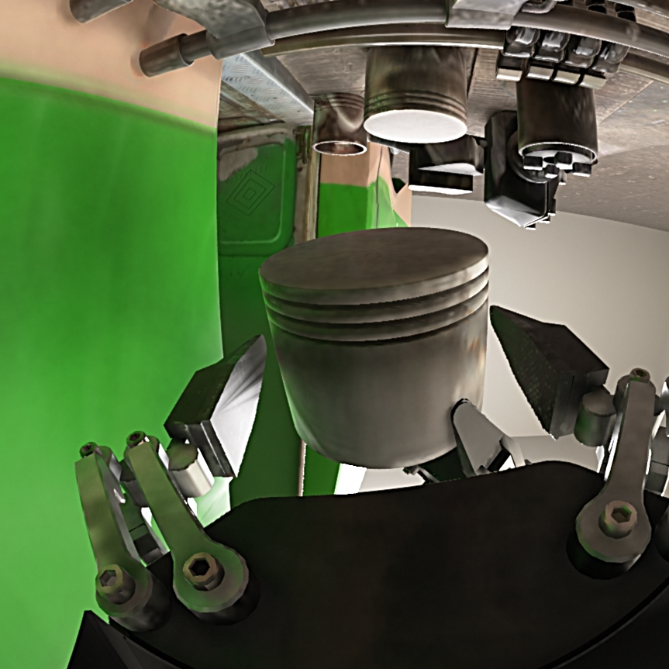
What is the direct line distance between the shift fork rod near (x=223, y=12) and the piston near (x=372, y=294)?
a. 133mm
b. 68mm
a.
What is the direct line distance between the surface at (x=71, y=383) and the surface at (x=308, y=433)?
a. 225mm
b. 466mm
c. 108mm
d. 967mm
c.
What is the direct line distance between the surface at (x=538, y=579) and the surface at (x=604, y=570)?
9mm.
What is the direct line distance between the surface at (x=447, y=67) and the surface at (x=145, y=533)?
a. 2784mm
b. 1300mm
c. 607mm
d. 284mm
d.
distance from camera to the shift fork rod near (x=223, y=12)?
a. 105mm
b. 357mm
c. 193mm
a.
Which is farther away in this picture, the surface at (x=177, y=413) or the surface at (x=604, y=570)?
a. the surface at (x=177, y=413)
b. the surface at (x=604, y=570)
a.
